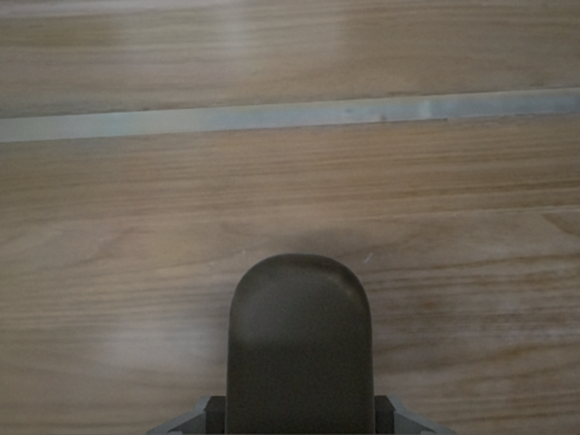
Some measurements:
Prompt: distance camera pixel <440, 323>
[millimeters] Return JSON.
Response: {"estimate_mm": 188}

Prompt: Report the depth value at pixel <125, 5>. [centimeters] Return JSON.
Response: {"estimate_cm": 22.5}

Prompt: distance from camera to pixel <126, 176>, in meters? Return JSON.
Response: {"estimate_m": 0.205}

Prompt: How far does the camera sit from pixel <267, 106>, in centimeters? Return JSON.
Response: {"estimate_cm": 21.1}

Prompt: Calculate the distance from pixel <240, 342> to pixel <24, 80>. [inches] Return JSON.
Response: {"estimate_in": 10.0}

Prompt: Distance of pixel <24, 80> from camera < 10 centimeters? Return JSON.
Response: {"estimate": false}

